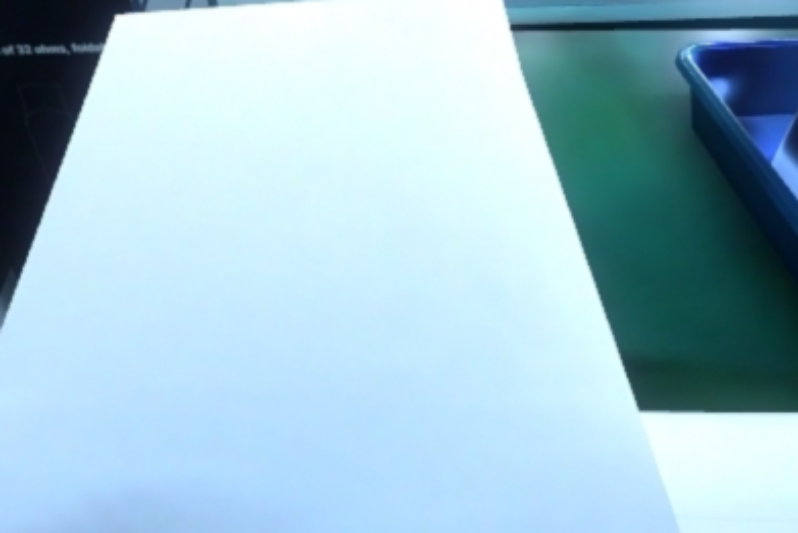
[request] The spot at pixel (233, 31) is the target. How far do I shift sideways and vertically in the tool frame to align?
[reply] The sideways and vertical offset from the gripper's axis to the spot at pixel (233, 31) is 2.4 centimeters to the left and 4.0 centimeters up.
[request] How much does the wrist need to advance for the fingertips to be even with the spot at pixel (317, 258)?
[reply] Estimated 3.8 centimeters.
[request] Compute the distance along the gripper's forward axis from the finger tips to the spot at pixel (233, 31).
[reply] About 9.3 centimeters, forward only.
